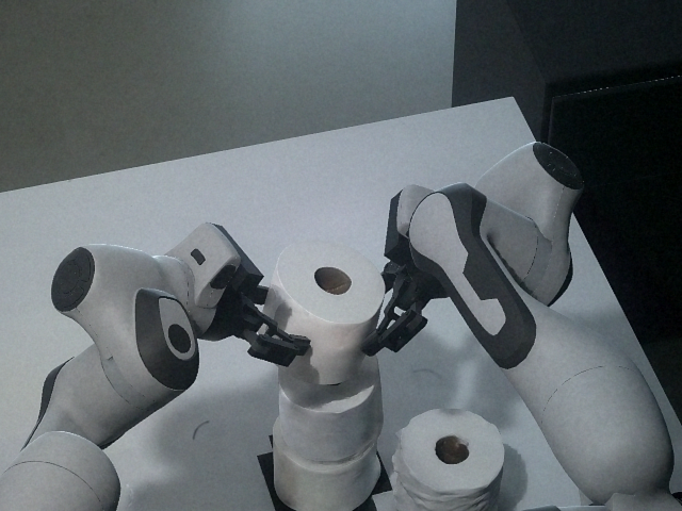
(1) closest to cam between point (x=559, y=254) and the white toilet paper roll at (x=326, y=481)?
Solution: point (x=559, y=254)
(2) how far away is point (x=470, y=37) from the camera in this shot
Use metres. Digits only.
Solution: 3.59
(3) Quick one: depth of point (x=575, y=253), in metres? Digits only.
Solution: 2.81
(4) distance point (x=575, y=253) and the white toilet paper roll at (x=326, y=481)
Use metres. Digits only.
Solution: 0.59
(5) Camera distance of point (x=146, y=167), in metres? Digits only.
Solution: 2.93
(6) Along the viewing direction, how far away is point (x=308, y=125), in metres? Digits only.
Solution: 4.10
